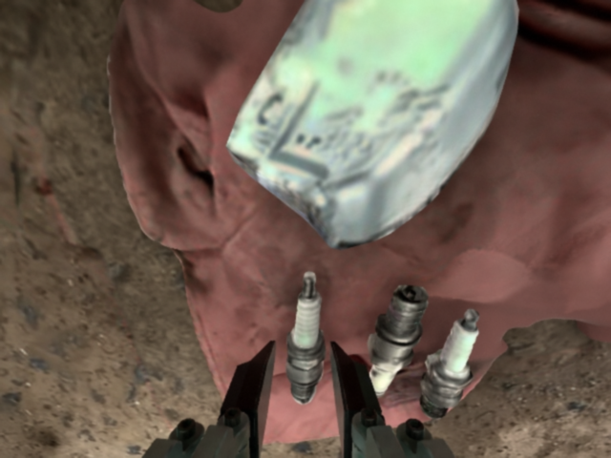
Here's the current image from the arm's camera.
If I'm looking through this camera, how far away is the silvery cover at (x=384, y=105), in centimetres? Roughly is fine. approx. 9 cm
What's the spatial distance between the spot at (x=416, y=173) and the spark plug at (x=385, y=355), in centimetres? Roughly is fine. approx. 9 cm
How far into the scene is the spot at (x=293, y=171), counting from the camera, in centimetres? Roughly is fine. approx. 9 cm
Is it more than 30 cm from the camera to the spark plug at (x=385, y=355)? Answer yes or no. no
How far off is the spot at (x=426, y=67) from whoever took this picture, in centimetres? Roughly is fine. approx. 8 cm
Say the depth of the spot at (x=305, y=125). (in centimetres) Roughly is fine. approx. 9 cm
Which is the more faraway one, the spot at (x=410, y=308) or the spot at (x=416, y=173)? the spot at (x=410, y=308)
Let me know the depth of the spot at (x=607, y=204). (in centimetres) Roughly is fine. approx. 11 cm
